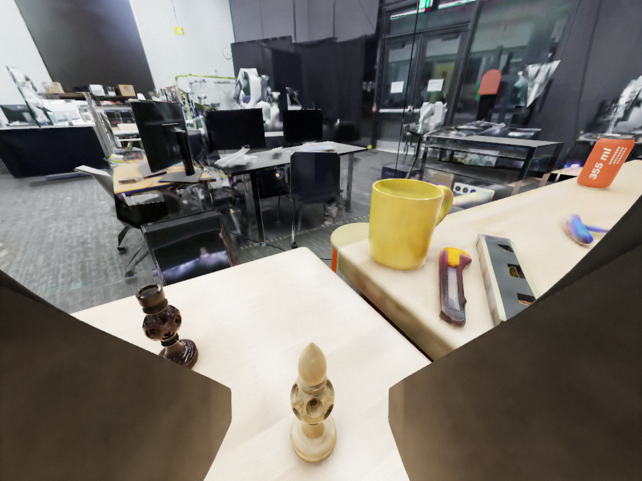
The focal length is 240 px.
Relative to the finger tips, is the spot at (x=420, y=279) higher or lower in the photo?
higher

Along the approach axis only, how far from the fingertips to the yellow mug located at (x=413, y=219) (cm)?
20.1 centimeters

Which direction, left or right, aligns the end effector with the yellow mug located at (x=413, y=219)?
right

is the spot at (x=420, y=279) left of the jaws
no

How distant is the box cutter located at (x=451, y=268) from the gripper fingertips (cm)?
27.7 centimeters

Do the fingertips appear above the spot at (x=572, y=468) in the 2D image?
yes

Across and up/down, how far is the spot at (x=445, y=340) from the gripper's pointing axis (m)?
right by 0.121 meters, then down by 0.049 meters

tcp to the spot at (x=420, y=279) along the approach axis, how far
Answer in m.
0.223 meters

